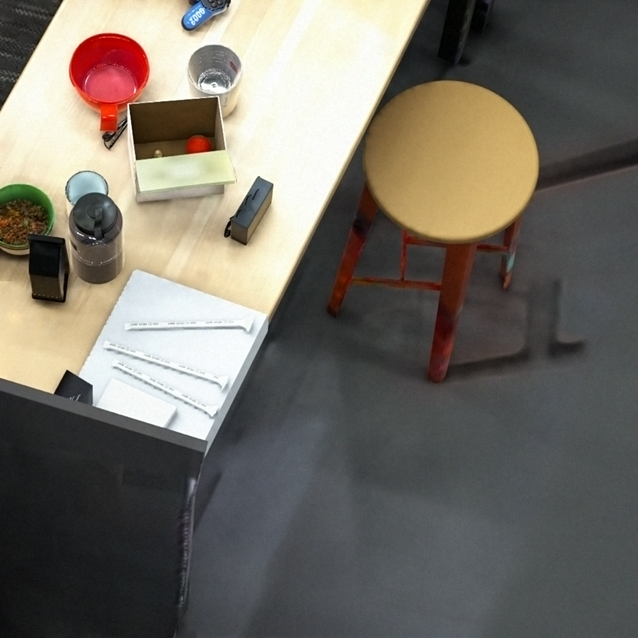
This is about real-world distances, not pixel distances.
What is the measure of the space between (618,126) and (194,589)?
141.1 centimetres

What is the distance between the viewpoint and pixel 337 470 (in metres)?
5.255

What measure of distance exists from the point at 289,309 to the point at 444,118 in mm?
722

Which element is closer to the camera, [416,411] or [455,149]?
[455,149]

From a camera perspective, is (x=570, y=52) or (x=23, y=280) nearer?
(x=23, y=280)

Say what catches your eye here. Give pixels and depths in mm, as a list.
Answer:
- translucent cup (207, 61): 4404 mm
- red measuring bowl (114, 57): 4467 mm
- box (180, 119): 4356 mm

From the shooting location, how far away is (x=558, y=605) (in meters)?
5.172

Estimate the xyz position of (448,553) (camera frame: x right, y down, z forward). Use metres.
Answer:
(0.268, 0.483, 5.201)

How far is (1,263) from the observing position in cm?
431.8

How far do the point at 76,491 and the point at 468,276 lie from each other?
1566 mm

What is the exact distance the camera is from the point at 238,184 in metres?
4.402

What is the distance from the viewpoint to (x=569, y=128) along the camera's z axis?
5.578m

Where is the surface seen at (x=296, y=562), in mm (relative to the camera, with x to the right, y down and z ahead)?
(-47, 500, 5176)

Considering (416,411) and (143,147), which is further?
(416,411)

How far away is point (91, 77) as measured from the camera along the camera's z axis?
446.5cm

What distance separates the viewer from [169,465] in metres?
3.335

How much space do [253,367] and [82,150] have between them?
1038mm

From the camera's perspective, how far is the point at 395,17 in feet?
14.928
